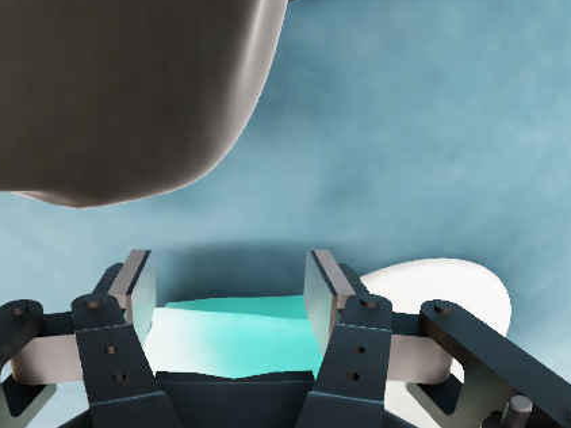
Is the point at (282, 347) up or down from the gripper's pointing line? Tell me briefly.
You'd move down.
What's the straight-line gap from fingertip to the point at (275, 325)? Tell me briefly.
Approximately 0.031 meters.
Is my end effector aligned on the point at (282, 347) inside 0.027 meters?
No.
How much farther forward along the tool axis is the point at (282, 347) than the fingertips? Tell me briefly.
Approx. 0.008 meters.
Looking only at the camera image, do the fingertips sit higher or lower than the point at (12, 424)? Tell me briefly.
In the camera image, the fingertips appear higher than the point at (12, 424).
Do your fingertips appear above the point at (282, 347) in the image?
Yes.
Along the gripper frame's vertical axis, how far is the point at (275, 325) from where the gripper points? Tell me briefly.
It's 0.024 meters down in the gripper's frame.
